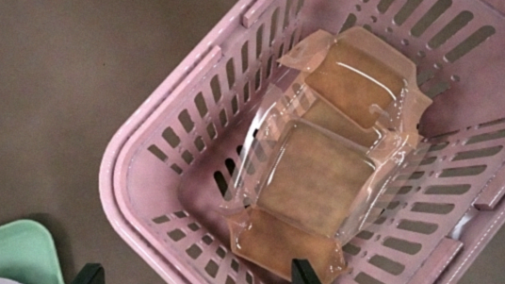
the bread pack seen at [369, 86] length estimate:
122 mm
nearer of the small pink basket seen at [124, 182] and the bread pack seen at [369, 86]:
the small pink basket
